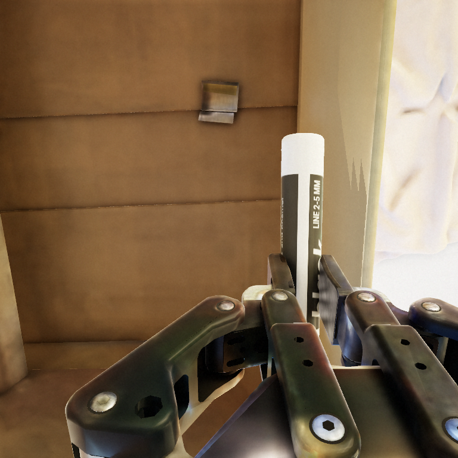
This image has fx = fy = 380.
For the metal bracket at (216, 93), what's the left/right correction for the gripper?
0.047 metres left

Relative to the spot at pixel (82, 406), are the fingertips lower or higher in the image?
higher

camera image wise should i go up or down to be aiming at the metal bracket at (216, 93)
up

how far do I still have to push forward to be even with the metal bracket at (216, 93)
0.289 metres

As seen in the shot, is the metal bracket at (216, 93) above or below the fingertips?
above

